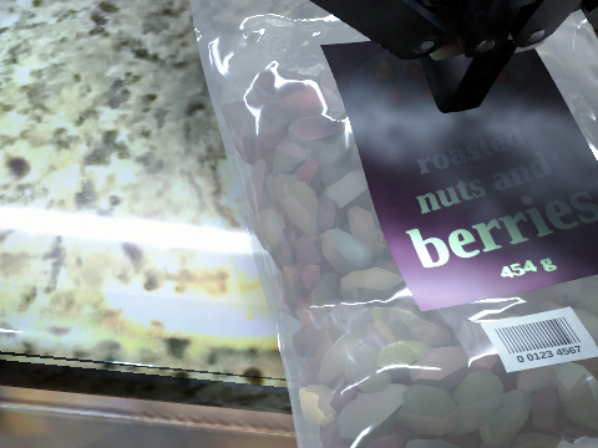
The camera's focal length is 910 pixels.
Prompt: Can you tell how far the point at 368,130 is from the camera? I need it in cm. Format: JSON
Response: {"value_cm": 28.0}

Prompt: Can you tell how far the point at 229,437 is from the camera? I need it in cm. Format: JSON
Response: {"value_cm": 41.0}

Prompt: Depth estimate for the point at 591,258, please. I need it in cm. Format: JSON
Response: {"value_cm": 25.1}

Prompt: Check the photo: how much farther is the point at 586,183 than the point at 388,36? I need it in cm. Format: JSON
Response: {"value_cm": 5.6}

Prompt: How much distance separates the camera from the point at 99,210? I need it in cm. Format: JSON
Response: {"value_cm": 32.7}

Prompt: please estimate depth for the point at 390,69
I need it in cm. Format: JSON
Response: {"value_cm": 29.5}

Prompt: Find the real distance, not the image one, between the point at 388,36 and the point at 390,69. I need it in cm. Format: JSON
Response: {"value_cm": 8.9}

